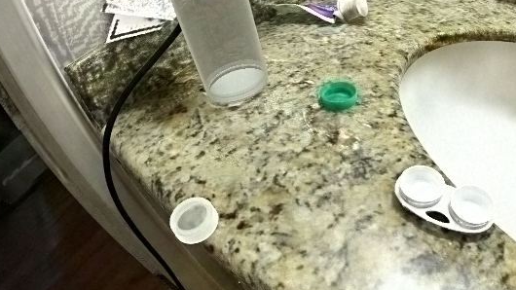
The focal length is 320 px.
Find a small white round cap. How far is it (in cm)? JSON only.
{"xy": [196, 225], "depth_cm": 18.4}
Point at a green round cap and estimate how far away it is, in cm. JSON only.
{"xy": [325, 93], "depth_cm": 26.1}
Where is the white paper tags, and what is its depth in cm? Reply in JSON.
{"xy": [145, 3], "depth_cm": 26.7}
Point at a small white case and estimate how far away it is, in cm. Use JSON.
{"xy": [432, 190], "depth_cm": 17.0}
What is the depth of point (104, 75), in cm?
29.3
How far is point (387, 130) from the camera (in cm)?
22.3
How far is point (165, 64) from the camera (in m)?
0.345
